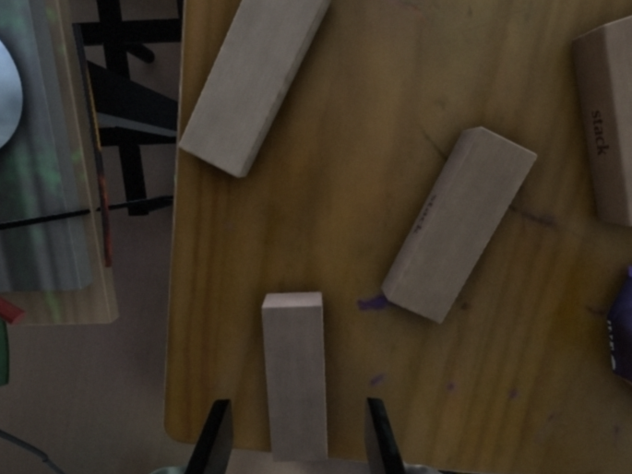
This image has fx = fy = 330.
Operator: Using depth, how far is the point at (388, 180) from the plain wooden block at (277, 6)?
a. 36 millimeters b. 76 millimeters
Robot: b. 76 millimeters
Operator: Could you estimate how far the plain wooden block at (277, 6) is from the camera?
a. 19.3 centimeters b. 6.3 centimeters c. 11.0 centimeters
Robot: c. 11.0 centimeters
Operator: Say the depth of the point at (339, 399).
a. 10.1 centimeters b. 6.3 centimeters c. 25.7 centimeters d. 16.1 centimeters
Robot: d. 16.1 centimeters
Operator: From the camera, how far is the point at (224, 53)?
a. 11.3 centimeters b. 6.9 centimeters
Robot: a. 11.3 centimeters
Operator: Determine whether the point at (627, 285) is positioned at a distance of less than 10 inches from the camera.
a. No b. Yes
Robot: b. Yes
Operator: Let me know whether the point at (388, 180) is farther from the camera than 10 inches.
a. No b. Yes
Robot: a. No
